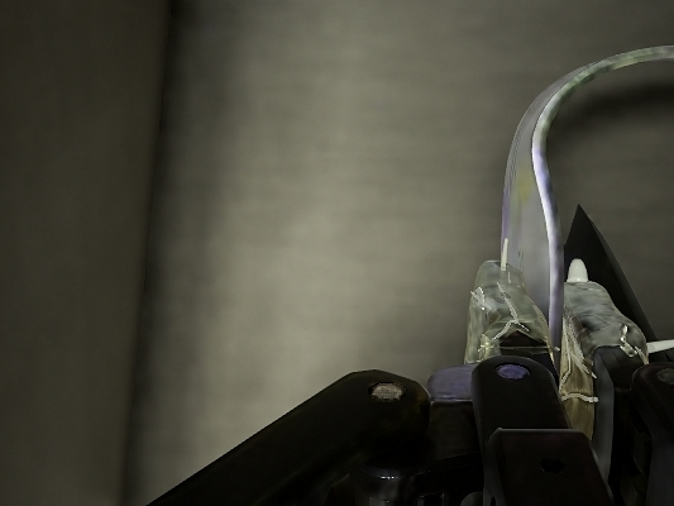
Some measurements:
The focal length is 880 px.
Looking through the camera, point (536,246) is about 15.9 cm away.
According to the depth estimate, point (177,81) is 25.6 cm from the camera.
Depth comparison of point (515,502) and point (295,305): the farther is point (295,305).
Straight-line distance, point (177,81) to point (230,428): 11.1 cm.
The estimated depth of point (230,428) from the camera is 28.7 cm.
